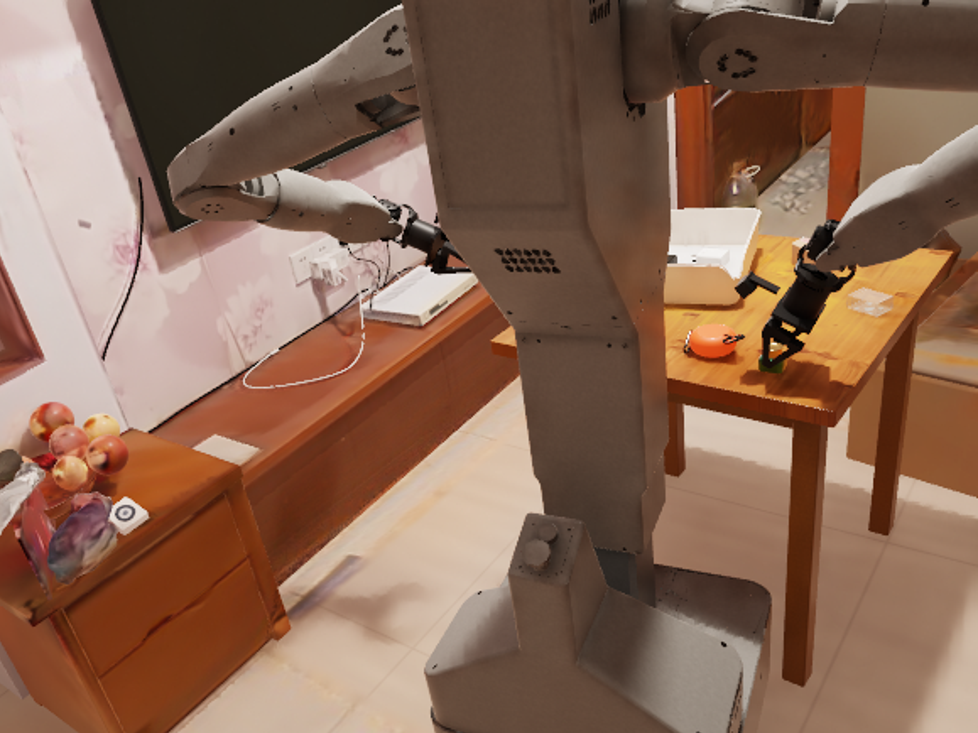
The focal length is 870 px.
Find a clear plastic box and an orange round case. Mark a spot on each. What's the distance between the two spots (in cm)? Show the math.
Clear plastic box: pixel (862, 301), depth ≈ 157.8 cm
Orange round case: pixel (718, 342), depth ≈ 151.4 cm
Gap across the image ≈ 29.2 cm
Depth gap = 157.8 − 151.4 = 6.4 cm
Total distance = √(gap across the image² + depth gap²) = √(29.2² + 6.4²) = 29.9 cm
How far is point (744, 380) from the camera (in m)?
1.454
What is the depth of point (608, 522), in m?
1.380
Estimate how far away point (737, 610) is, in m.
1.584
